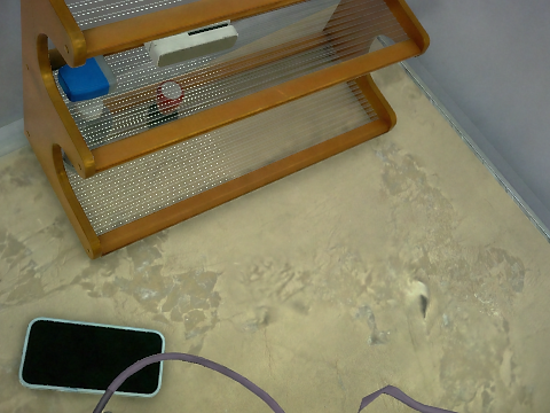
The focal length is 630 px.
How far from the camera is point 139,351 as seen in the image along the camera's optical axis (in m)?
0.708

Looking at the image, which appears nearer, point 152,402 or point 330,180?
point 152,402

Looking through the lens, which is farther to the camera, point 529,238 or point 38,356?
point 529,238

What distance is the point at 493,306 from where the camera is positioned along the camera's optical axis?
91.0cm

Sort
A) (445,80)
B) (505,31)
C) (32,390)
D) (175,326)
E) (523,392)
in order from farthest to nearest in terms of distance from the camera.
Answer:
1. (445,80)
2. (505,31)
3. (523,392)
4. (175,326)
5. (32,390)

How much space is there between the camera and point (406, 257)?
2.938 feet

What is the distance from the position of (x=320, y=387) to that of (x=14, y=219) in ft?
1.371

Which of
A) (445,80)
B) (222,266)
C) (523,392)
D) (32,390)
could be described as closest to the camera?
(32,390)

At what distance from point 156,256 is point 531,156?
62.9cm

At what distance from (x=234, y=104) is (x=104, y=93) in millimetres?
143

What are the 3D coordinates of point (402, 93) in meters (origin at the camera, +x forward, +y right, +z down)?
(1.025, 0.206, -0.182)

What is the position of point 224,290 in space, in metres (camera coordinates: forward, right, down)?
(0.784, -0.064, 0.105)

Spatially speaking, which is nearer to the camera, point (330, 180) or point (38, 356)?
point (38, 356)

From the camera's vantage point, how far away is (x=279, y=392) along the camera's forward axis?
2.475ft

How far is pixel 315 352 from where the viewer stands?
0.791 meters

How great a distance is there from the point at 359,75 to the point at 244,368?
0.387 metres

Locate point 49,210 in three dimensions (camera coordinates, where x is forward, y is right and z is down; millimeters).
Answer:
(752, -271, 5)

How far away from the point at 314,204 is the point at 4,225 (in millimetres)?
402

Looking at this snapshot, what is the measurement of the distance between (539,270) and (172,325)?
0.569 metres

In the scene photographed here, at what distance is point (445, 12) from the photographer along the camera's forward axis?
1.012 meters

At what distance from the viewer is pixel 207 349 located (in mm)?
747

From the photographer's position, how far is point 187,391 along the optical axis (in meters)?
0.719

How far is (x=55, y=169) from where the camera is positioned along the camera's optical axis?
2.341ft
